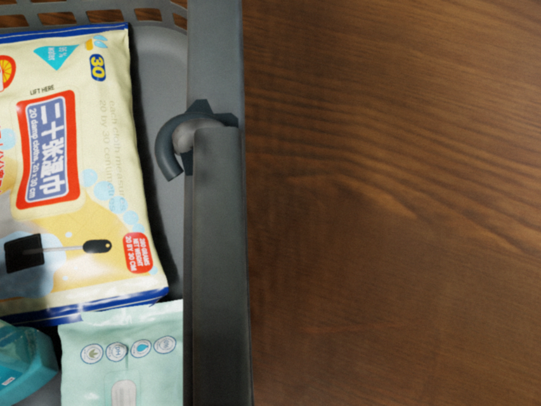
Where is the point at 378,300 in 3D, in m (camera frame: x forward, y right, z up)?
(0.431, 0.074, -0.067)

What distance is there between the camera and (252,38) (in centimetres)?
52.1

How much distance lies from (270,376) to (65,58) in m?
0.258

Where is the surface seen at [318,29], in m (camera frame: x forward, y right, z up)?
(0.521, 0.040, 0.144)

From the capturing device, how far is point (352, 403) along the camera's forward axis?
1.333 ft

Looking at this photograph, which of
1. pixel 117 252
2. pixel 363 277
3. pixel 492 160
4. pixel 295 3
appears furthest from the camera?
pixel 295 3

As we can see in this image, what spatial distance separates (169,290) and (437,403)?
18.9 cm

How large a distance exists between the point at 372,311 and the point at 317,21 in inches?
9.76

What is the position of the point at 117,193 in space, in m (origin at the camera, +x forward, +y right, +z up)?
(0.399, -0.096, 0.006)

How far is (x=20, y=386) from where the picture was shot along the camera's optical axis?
36.4cm

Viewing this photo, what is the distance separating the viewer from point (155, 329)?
0.381m

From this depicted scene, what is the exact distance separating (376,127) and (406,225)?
0.083m

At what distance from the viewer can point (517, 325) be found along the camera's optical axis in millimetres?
420

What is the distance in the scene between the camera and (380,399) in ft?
1.332

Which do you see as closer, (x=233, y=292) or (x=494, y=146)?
(x=233, y=292)

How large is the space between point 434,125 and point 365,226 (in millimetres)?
101

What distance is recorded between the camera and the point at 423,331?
42.2 cm

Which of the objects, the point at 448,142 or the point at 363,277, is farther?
the point at 448,142

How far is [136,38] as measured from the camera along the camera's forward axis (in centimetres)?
48.4

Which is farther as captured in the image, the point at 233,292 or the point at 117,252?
the point at 117,252

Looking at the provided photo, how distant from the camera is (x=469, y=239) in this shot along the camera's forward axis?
0.445m

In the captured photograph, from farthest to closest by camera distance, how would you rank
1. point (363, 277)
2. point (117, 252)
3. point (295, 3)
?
point (295, 3), point (363, 277), point (117, 252)

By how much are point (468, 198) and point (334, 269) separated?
0.373 feet
